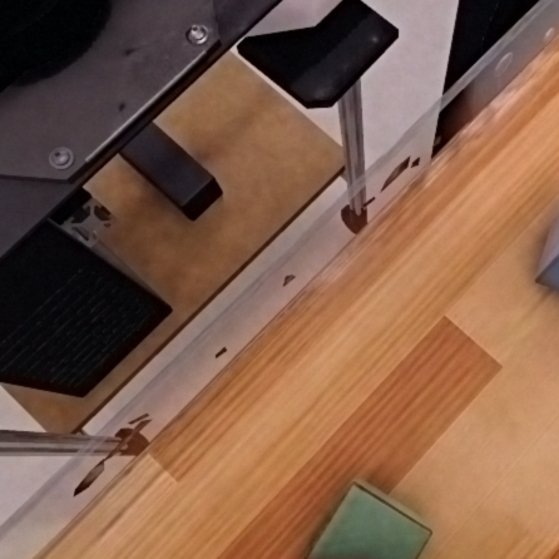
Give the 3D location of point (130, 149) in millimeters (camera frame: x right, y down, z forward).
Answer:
(-163, -135, 667)

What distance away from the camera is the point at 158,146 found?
2.168 feet

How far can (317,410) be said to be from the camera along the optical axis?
15.2 centimetres

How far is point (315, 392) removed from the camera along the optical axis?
155 mm

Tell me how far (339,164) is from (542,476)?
55.9 centimetres

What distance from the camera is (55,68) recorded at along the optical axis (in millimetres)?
217

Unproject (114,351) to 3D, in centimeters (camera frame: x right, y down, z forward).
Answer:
(-18.3, 10.6, 56.2)

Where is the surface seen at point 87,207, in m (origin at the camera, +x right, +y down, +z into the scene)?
(-0.081, -0.023, 0.241)

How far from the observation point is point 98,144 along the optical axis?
0.199 m

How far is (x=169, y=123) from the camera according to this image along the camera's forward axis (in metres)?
0.722

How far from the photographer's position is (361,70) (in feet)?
0.828

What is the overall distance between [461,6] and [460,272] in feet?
1.277

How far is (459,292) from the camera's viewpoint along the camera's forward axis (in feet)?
0.517

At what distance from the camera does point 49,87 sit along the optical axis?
214 millimetres
